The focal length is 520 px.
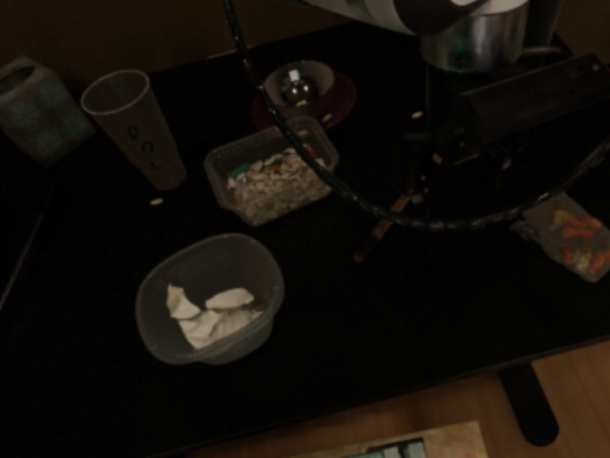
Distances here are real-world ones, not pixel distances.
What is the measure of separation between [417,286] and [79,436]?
1.484 ft

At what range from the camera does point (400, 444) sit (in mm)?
454

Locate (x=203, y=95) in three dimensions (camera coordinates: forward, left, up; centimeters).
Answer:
(104.8, 18.7, 25.1)

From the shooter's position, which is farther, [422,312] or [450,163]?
[422,312]

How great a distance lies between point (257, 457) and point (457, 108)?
111.8cm

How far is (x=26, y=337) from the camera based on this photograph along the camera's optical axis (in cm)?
76.4

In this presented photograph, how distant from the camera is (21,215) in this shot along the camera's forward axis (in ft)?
3.075

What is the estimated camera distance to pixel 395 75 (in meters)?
0.958

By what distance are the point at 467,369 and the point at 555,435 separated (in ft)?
2.353

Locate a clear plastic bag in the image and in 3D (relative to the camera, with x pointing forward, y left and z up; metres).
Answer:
(574, 243), at (0.613, -0.338, -0.018)

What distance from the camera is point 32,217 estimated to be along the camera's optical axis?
928 mm

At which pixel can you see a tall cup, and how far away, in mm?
(137, 116), 771 mm

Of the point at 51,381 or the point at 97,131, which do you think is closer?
the point at 51,381

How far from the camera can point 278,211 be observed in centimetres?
78.3

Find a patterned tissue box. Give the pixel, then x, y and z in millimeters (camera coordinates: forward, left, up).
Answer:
(48,127), at (978, 436, 171)

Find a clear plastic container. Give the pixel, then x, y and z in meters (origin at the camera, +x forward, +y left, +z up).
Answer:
(243, 153), at (0.826, 0.089, 0.113)

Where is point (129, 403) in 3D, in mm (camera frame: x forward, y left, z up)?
(656, 213, -217)

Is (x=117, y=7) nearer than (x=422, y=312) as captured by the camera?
No

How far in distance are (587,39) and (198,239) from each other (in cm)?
102.4

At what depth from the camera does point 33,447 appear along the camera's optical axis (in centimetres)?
65.0

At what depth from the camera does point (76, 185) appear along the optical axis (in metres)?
0.957
